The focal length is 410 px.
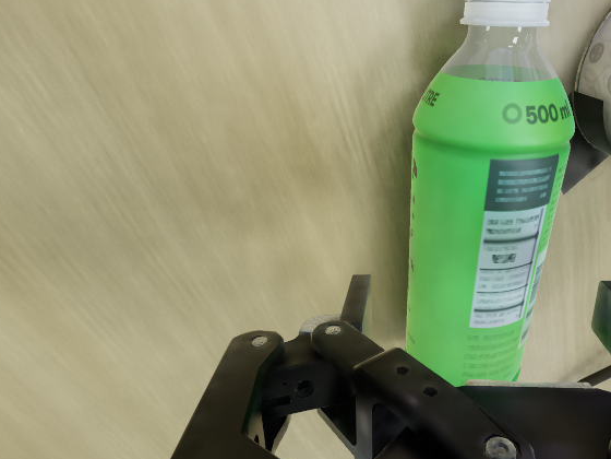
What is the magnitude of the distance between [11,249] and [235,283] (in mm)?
95

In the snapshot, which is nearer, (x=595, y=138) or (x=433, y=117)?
(x=433, y=117)

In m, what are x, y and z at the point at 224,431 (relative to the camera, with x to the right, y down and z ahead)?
(-0.014, 0.039, 0.084)

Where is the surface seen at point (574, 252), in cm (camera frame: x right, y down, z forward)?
(17.5, 1.5, 23.4)

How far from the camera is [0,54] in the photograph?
0.599 ft

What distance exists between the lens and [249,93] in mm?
188

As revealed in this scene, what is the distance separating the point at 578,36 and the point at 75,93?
0.722ft

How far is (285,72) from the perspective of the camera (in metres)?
0.184

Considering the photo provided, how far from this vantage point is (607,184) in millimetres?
211

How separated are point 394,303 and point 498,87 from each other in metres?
0.148

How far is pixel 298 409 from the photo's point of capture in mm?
115

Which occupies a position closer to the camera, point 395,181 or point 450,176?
point 450,176

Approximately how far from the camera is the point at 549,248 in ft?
0.759

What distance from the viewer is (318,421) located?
0.293 meters

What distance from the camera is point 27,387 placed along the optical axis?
26.1 centimetres

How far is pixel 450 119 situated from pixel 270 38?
3.27 inches

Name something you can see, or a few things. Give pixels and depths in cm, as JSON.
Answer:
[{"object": "green tea bottle", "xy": [504, 204], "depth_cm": 14.2}]
